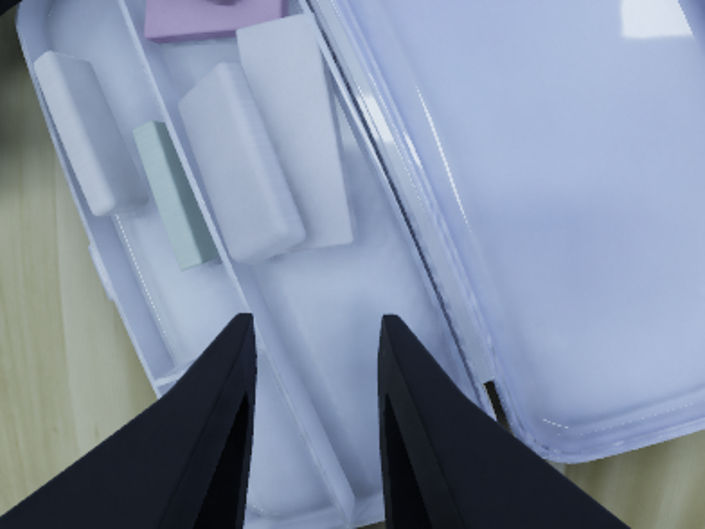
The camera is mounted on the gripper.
Estimate the camera's range to the white eraser at (81,101). Measure in mm. Number only.
161

fingers to the surface at (207,333) how far
Measure in mm. Number only.
73

how far left-right is the white eraser at (81,101) relative to the hand
Measure in mm. Number only. Positive means right.
-69

Under 23 millimetres from my fingertips to the surface at (457,360)? Yes or no?
No.

How far forward until the jaws are level with the surface at (472,179) (mm)? Number only.
53

Identify whether the surface at (472,179) is left or right of the gripper in the image.
right

